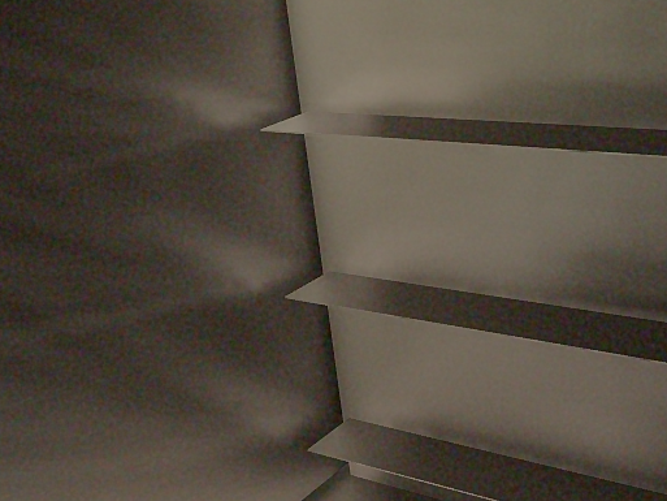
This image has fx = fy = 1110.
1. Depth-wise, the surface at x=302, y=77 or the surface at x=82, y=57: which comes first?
surface at x=82, y=57
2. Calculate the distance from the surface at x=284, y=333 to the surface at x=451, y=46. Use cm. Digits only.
20.7
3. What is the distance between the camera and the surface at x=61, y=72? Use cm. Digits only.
52.5
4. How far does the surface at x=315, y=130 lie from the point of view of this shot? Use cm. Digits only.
59.7
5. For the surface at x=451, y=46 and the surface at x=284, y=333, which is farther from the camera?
surface at x=284, y=333
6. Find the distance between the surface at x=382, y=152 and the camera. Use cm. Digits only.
62.6
